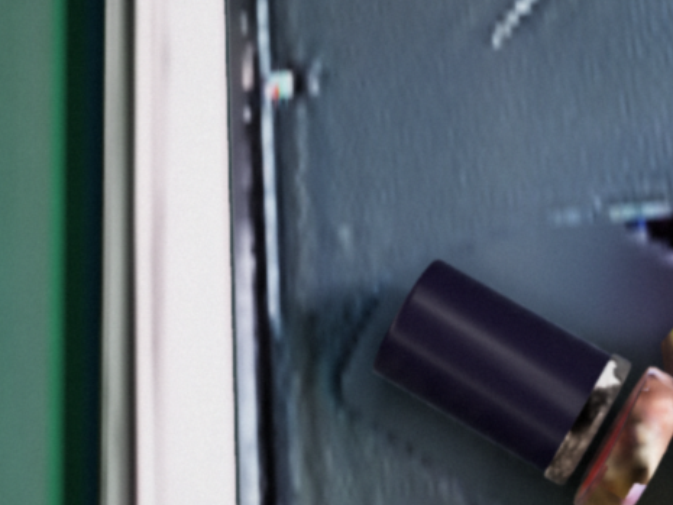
Check: the white rail at (x=188, y=262) nearer than 30 centimetres to camera? Yes or no?

no

Check: the dark cylinder at (x=501, y=350) nearer than 100 centimetres to camera? Yes or no?

yes

Check: the surface at (x=280, y=469) nearer than 100 centimetres to camera? Yes or no?

yes

Check: the surface at (x=103, y=279) nearer than 81 centimetres to camera? Yes or no?

yes

Check: the surface at (x=162, y=106) nearer than 28 centimetres to camera? Yes or no?

no

Check: the surface at (x=167, y=168) nearer than 40 centimetres to camera? Yes or no?

no

If you measured straight from the white rail at (x=188, y=262) to the surface at (x=162, y=106) with a ruler, what would you get?

about 8.5 centimetres

How far back from the lens is the surface at (x=495, y=187)?

about 63.0 centimetres

